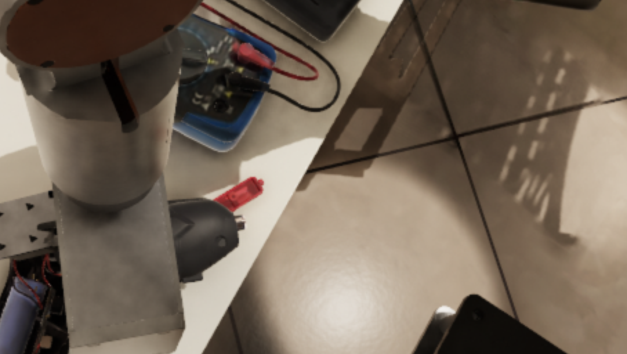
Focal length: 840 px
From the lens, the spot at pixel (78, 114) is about 24.6 cm away.
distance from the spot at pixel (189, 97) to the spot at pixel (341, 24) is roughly 13.0 cm
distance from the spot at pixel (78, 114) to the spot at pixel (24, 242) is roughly 18.3 cm
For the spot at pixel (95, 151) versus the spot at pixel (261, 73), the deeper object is the spot at pixel (261, 73).
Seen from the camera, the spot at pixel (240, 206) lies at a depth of 54.9 cm.
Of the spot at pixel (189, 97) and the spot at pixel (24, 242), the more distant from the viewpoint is the spot at pixel (189, 97).
